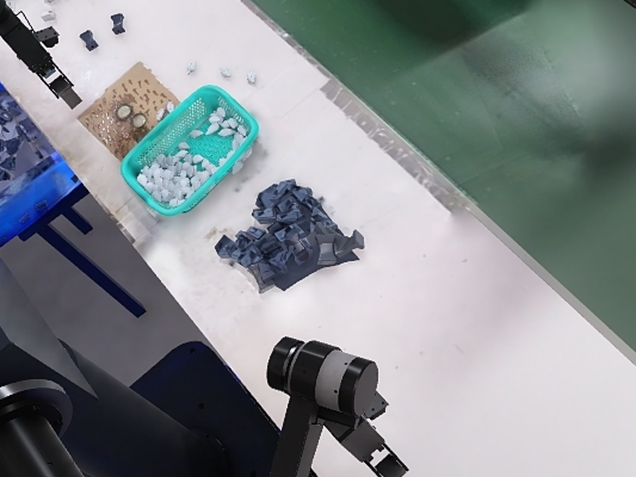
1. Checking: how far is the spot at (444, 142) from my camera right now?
1.70 m
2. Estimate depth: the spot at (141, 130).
1.89 m
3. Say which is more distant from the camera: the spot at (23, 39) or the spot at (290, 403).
the spot at (23, 39)
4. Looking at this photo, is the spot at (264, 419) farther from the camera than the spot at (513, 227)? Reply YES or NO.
YES
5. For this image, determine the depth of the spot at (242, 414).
2.13 m
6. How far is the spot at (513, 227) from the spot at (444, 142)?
0.19 m
